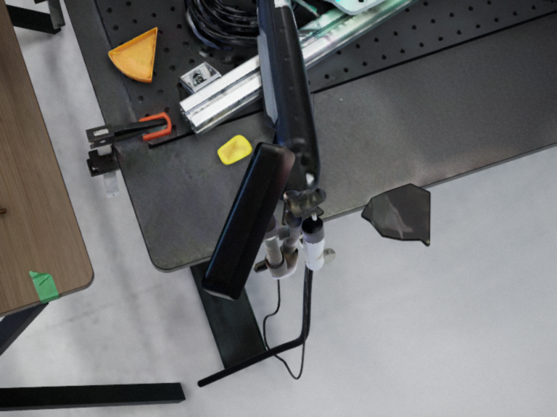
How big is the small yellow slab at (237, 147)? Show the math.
Actual size: about 4.1 cm
Edge pixels: (220, 158), (247, 141)
Size in the image = sqrt((247 - 220)^2 + (158 - 141)^2) = 32 px
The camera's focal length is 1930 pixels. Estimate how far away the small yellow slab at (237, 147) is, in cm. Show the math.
Depth = focal length * actual size / size in the image = 1930 * 4.1 / 32 = 247.3 cm
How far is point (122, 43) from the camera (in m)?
2.442
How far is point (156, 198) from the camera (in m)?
2.390
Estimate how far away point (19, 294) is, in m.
2.361
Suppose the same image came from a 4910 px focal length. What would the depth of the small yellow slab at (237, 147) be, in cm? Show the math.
Depth = focal length * actual size / size in the image = 4910 * 4.1 / 32 = 629.1 cm
